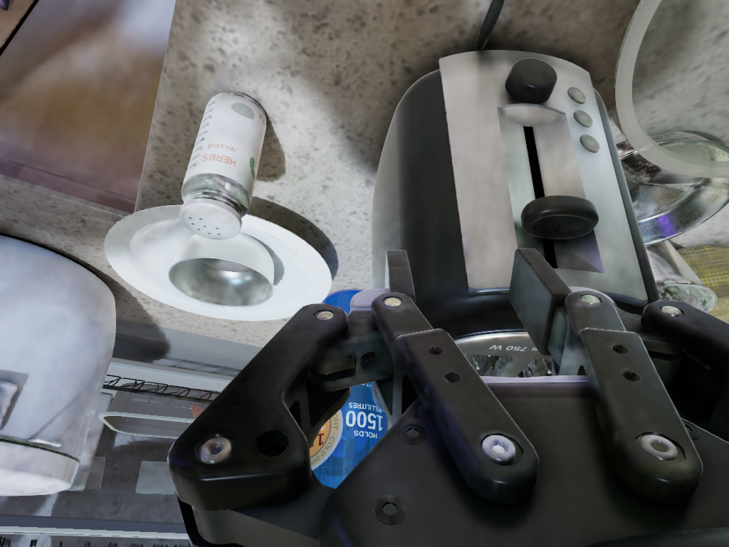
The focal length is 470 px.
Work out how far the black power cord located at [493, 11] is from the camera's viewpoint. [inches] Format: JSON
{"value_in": 11.1}
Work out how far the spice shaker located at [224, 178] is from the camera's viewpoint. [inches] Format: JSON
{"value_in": 11.9}
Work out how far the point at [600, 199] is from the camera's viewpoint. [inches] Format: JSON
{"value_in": 9.8}
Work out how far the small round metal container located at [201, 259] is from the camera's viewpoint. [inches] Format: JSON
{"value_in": 21.2}
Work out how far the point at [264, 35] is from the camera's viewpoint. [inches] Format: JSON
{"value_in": 12.1}
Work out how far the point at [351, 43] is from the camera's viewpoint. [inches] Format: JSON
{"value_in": 12.2}
